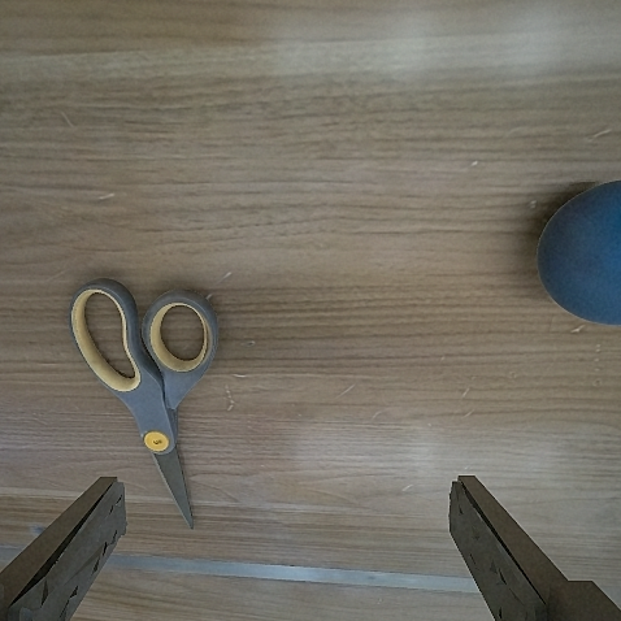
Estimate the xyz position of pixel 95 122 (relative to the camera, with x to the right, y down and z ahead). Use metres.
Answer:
(-0.100, -0.088, 0.185)

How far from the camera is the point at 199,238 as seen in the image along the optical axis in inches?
8.12

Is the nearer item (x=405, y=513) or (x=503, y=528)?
(x=503, y=528)

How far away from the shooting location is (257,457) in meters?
0.27

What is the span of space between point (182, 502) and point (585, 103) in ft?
1.07

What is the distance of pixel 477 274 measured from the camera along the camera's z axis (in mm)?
202

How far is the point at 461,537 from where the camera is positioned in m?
0.10

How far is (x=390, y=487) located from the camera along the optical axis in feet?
0.90

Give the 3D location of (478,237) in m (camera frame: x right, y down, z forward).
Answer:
(0.081, -0.035, 0.194)

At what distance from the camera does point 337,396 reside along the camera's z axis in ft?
0.80

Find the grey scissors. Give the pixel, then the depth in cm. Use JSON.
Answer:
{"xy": [161, 399], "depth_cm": 24.2}

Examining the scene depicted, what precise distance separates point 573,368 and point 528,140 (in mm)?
125

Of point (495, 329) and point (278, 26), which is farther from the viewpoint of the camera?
point (495, 329)

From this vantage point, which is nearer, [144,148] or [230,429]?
[144,148]

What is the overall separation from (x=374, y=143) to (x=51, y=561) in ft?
0.59

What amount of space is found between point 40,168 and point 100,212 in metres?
0.03

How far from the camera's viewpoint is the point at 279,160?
18.6 centimetres

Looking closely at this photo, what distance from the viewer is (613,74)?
16.1 centimetres
